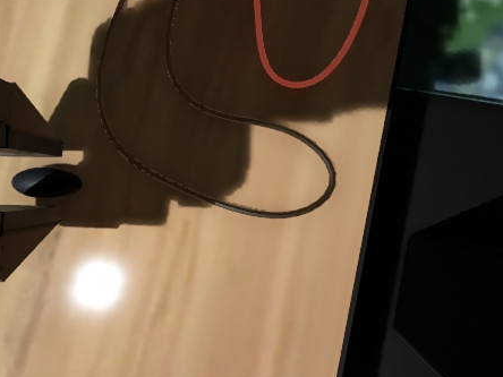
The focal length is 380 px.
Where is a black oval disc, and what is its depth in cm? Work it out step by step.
Pixel: (26, 181)
Endpoints: (11, 182), (82, 182)
Apparent size = 82 - 11 = 71 px
True size ~ 3.1 cm
Distance = focal length * true size / apparent size = 380 * 3.1 / 71 = 16.6 cm
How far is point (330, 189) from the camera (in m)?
0.156
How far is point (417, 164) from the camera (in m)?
0.559
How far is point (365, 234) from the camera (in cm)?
15.9
